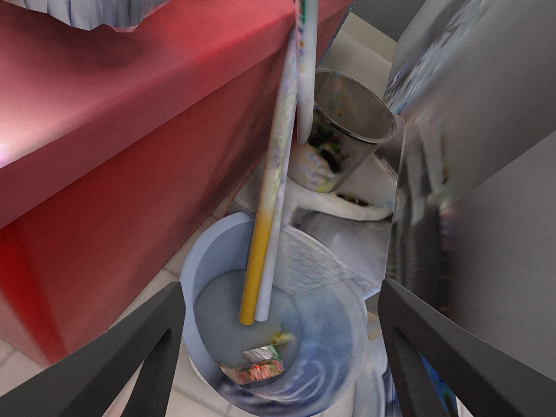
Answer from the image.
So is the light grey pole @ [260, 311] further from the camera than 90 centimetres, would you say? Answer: no
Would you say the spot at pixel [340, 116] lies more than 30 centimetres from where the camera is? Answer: yes
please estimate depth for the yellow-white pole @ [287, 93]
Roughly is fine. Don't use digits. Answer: forty-five centimetres
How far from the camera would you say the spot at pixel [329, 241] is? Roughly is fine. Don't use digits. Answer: fifty-eight centimetres
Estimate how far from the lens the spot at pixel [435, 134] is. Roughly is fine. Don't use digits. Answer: eighty-three centimetres
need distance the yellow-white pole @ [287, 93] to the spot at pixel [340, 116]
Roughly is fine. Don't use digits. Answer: twenty-seven centimetres
